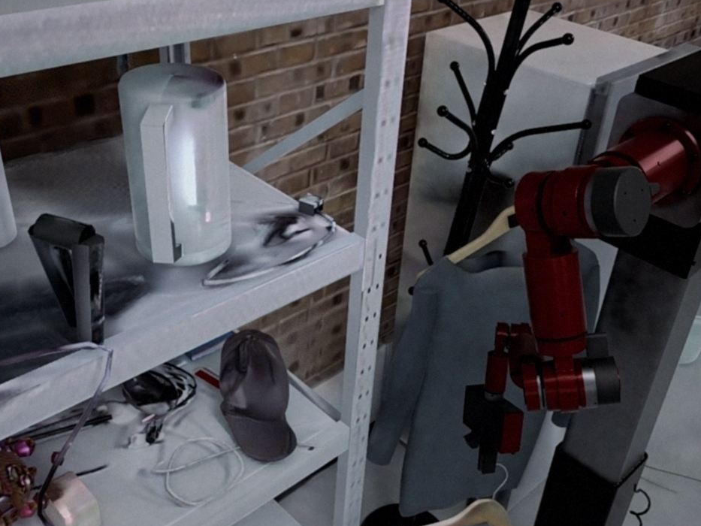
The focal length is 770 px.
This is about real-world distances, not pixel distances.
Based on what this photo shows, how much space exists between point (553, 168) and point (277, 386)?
37.27 inches

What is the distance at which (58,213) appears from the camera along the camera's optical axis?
48.93 inches

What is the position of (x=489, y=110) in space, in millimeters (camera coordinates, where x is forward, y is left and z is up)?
(1652, -299, 328)

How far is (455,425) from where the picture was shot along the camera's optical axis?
183.6 cm

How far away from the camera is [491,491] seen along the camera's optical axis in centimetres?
204.0

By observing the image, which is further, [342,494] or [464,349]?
[464,349]

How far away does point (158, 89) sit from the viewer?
1.005 meters

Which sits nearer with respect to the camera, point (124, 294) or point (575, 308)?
point (124, 294)

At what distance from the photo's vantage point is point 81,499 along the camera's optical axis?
119.9 cm

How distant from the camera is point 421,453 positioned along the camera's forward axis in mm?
1859

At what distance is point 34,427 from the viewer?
141.0 centimetres

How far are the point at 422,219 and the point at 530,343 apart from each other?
39.70 inches

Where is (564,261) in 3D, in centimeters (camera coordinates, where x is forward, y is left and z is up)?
(115.0, -32.1, 0.2)

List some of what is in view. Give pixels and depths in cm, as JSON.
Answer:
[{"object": "black coat rack", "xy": [481, 131], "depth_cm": 168.1}, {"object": "grey baseball cap", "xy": [258, 353], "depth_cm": 142.9}, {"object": "black looped gadget", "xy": [155, 400], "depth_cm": 143.4}, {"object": "small cream block", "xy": [68, 500], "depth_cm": 119.5}, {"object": "pale cylinder", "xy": [180, 173], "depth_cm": 104.8}]

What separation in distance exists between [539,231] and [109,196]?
0.710 meters

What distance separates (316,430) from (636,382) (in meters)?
0.664

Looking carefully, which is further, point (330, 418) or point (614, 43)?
point (614, 43)

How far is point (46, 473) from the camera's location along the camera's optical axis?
1.322 meters
